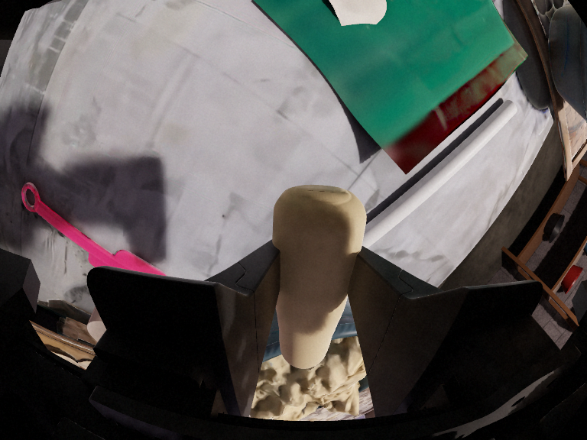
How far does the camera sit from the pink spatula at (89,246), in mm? 191 millimeters.
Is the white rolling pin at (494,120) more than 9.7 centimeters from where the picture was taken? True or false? True.
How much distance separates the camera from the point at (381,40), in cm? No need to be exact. 16 centimeters.
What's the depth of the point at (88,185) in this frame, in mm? 169 millimeters.
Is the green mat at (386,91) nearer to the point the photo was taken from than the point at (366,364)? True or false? False.
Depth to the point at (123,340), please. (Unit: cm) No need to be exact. 4 centimeters.
